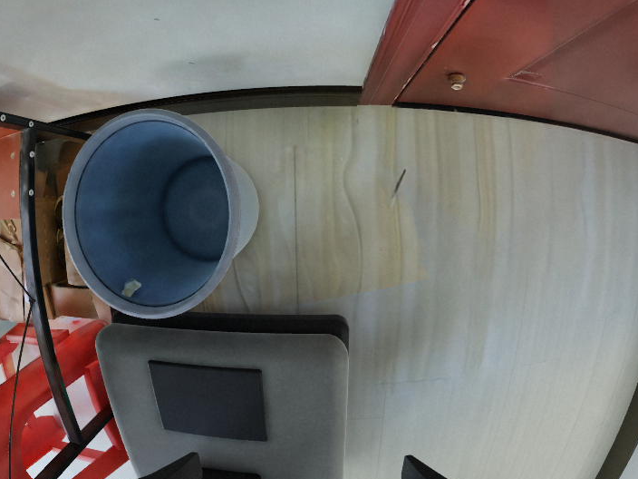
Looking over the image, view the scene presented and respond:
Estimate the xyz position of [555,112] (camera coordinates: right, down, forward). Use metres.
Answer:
(0.519, -0.276, 0.561)

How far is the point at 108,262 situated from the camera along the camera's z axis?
434 millimetres

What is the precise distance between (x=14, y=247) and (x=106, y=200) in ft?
1.319

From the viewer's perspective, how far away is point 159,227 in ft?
2.058

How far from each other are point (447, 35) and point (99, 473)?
1.052 m

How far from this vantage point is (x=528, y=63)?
1.207ft

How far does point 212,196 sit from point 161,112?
30.0 cm

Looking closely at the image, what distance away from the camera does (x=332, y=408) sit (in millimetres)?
493

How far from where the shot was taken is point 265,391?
0.487m

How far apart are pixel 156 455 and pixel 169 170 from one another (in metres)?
0.584

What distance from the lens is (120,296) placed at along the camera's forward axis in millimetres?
399

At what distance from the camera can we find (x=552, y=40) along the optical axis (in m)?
0.287

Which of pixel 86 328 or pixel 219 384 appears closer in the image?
pixel 219 384

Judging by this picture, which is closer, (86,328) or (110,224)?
(110,224)

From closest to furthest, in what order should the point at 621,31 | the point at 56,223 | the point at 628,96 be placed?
1. the point at 621,31
2. the point at 628,96
3. the point at 56,223

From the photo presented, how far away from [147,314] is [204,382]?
0.561 ft

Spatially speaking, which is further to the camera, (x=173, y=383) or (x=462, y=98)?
(x=462, y=98)

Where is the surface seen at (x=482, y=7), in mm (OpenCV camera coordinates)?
(173, -242, 258)

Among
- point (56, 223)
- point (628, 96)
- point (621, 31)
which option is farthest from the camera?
point (56, 223)

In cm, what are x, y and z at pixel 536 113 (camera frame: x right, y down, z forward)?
(48.7, -27.8, 59.0)

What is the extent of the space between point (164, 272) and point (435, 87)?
22.72 inches

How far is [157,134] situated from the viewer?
436 mm

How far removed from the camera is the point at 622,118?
48.9 cm
